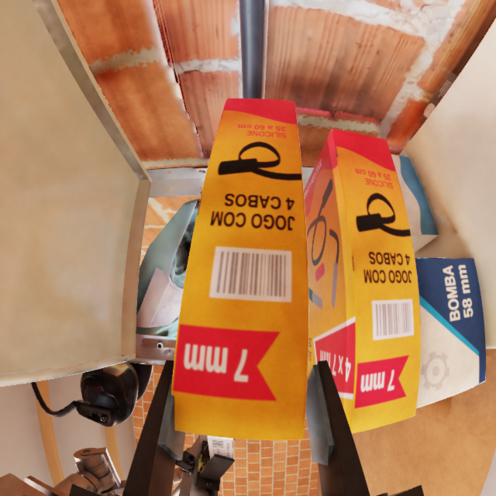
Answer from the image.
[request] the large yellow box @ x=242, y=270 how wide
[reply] It measures about 2.1 inches.
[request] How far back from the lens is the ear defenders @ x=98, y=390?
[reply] Around 9.5 inches.
